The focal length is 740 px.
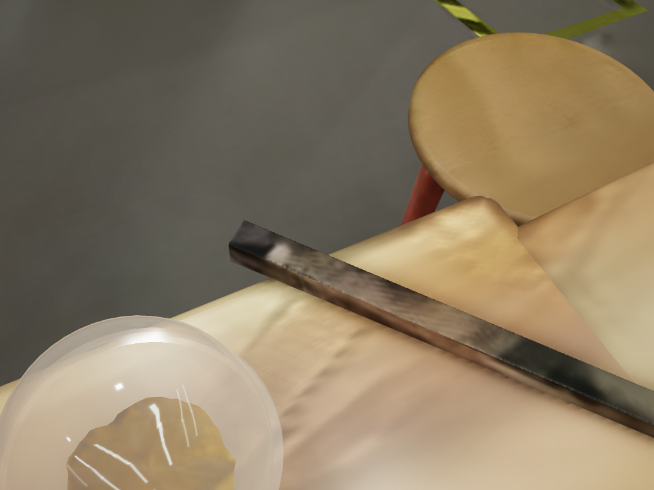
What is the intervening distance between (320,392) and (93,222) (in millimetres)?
1379

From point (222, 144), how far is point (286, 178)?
0.18 meters

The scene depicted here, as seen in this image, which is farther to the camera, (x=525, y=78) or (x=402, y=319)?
(x=525, y=78)

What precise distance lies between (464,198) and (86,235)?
3.244 feet

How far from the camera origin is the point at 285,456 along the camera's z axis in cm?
30.1

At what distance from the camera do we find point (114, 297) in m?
1.50

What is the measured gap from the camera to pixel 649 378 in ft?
1.08

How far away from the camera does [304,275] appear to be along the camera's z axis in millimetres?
336

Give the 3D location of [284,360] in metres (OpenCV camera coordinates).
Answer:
(-0.019, 0.051, 0.326)

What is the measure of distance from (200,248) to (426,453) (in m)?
1.31

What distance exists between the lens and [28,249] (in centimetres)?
155.1

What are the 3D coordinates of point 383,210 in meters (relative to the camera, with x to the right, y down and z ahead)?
(0.126, -0.076, 1.656)

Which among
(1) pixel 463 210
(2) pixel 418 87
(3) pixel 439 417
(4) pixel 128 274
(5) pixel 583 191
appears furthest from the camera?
(4) pixel 128 274

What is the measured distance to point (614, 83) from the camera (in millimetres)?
965

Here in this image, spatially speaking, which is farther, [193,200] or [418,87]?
[193,200]

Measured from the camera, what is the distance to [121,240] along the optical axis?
157.5 centimetres

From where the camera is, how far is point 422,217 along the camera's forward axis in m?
0.38

